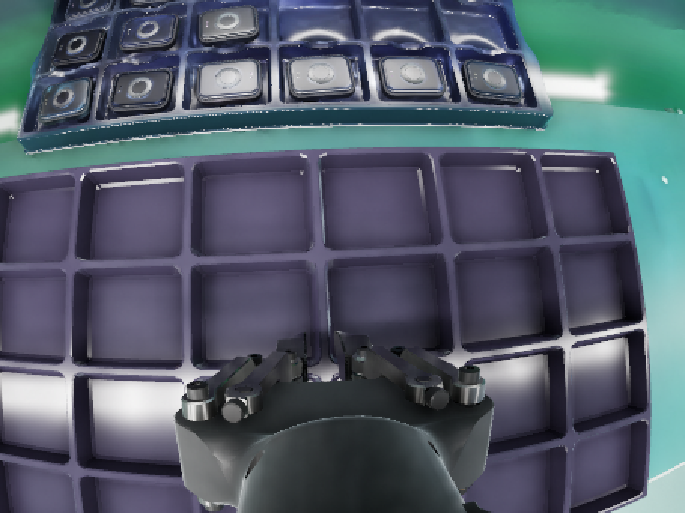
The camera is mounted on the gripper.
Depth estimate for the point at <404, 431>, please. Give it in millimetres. approximately 87mm
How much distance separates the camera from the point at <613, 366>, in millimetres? approximately 250mm
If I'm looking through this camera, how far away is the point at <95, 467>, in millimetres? approximately 193mm
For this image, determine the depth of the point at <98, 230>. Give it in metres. approximately 0.235m
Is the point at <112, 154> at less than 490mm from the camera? yes
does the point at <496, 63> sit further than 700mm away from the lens no
